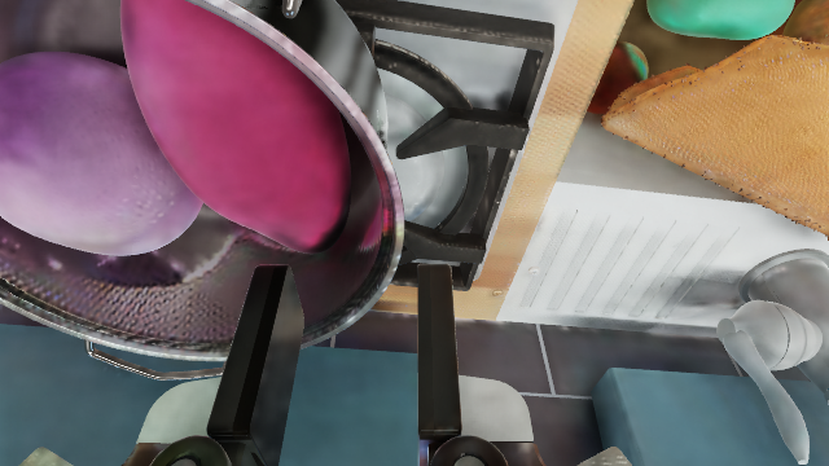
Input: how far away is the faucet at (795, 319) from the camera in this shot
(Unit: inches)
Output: 9.8 inches.
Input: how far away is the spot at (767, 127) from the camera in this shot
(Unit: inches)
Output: 8.1 inches.
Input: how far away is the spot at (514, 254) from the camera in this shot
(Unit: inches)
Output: 11.1 inches.
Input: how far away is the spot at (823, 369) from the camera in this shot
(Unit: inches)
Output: 9.9 inches.
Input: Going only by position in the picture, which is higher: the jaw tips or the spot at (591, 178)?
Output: The spot at (591, 178).
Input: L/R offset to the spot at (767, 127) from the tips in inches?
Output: Right: 6.2 inches.
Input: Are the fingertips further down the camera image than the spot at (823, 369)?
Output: Nope.
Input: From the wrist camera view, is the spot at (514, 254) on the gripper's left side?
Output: Nope.
